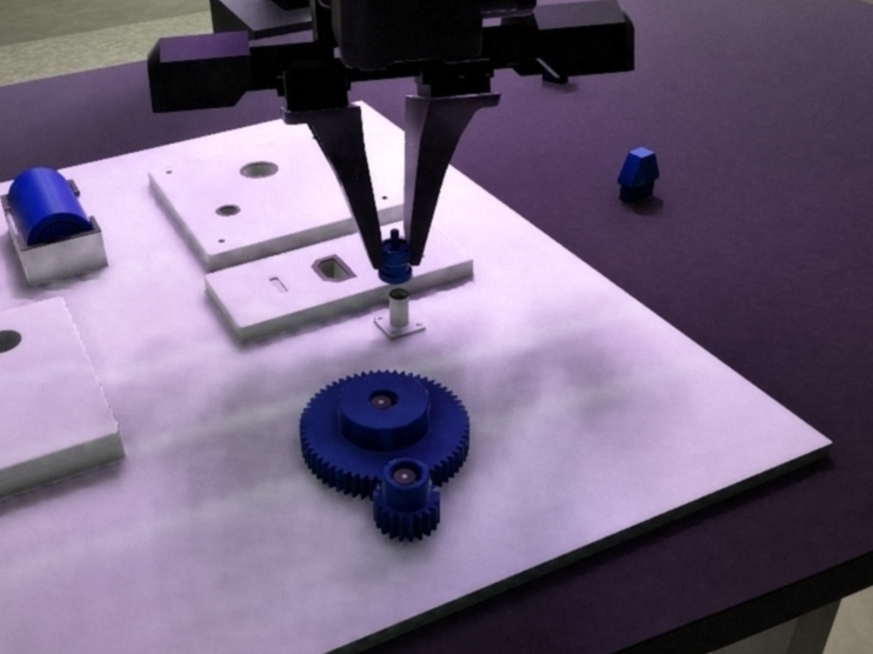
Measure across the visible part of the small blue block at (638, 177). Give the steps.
Real size: about 2.9 cm
Edge pixels: (628, 203), (649, 150)
Size in pixels = sqrt((649 - 628)^2 + (203 - 150)^2) = 57 px
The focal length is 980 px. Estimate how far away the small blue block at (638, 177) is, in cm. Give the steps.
Depth = focal length * real size / size in pixels = 980 * 2.9 / 57 = 49.9 cm
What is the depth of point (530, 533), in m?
0.325
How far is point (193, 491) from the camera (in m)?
0.352
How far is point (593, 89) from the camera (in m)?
0.657
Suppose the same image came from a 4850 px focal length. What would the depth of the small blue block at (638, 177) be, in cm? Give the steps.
Depth = focal length * real size / size in pixels = 4850 * 2.9 / 57 = 246.8 cm
